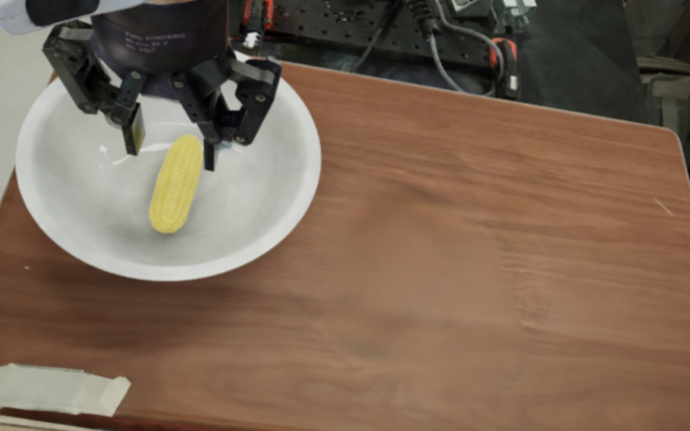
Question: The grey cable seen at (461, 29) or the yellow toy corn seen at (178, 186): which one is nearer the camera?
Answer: the yellow toy corn

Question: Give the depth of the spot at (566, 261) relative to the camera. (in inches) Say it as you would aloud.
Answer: twenty-two inches

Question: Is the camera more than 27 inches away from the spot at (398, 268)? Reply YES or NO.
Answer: NO

